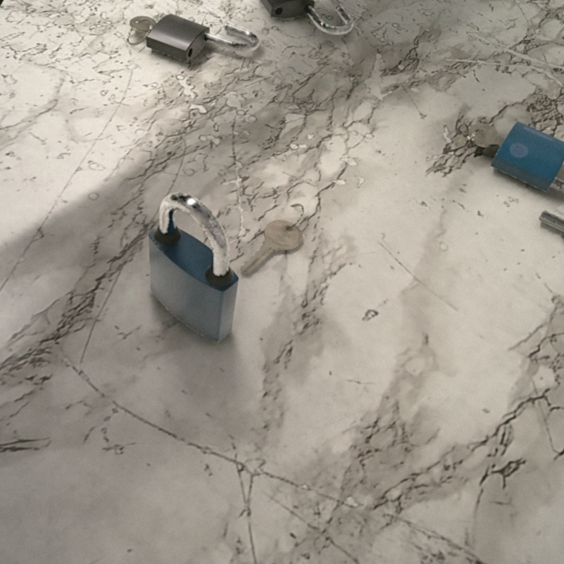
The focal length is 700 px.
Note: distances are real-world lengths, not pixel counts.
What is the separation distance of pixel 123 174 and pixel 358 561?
0.748 feet

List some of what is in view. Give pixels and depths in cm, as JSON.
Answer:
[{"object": "metal key", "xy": [282, 241], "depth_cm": 35.8}, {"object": "blue padlock", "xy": [532, 146], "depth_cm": 40.9}]

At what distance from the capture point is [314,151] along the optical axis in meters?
0.407

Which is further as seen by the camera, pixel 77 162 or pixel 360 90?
pixel 360 90

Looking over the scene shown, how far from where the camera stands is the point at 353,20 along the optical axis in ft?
1.627

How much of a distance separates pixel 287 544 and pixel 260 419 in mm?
53

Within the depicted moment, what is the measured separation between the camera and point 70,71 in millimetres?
423

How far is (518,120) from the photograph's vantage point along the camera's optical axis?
1.477 feet

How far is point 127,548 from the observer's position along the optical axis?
0.257 meters

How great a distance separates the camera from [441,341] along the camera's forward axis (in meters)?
0.336

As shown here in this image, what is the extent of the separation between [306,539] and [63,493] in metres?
0.096

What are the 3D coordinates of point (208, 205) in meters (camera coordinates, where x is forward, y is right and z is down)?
(0.370, -0.039, -0.040)

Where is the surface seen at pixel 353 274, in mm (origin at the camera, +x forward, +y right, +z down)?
(354, 36, -3)

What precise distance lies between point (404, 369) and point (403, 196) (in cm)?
11.2

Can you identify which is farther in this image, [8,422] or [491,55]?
[491,55]

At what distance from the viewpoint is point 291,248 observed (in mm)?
357

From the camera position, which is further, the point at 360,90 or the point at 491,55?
the point at 491,55

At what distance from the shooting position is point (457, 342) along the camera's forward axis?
0.337 m
